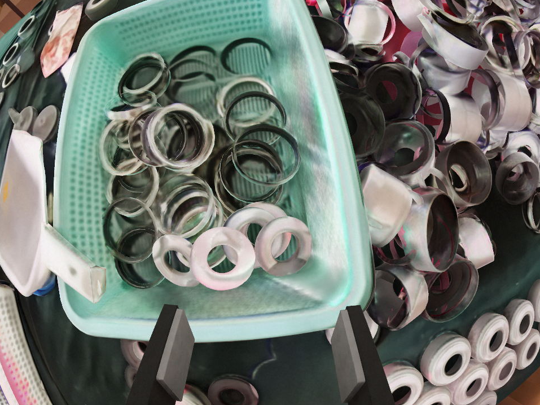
**What distance separates the sleeve @ x=494, y=325 from the camera? (Unit: cm) Round it. Use a full sentence.**
The scene depth at the sleeve @ x=494, y=325 is 21 cm.

**Give the depth of pixel x=7, y=186 relative to the camera. (Unit: cm) Round it. Use a full sentence.**
The camera is separated from pixel x=7, y=186 by 27 cm.

**Which sits in front relative to the camera, pixel x=433, y=154 or the ring @ x=130, y=163? Use a full sentence.**
Of pixel x=433, y=154 and the ring @ x=130, y=163, the camera is closer to pixel x=433, y=154.

**I need to know: is the washer @ x=264, y=260 over 16 cm from the camera? (yes/no)**
Yes

**Does the gap between the lens and pixel x=113, y=151 exceed 70 cm? (yes/no)**
No

